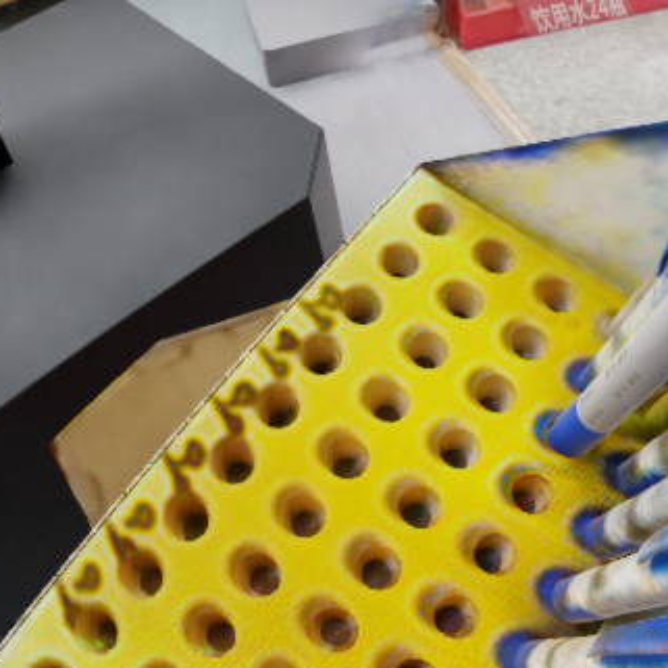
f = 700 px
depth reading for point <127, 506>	0.146 m.
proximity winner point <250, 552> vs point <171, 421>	Point <250, 552>.
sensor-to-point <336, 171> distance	0.923 m.
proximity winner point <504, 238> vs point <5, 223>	Point <504, 238>.
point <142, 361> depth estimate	0.216 m.
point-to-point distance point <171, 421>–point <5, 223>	0.440 m.
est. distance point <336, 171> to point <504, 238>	0.773 m.
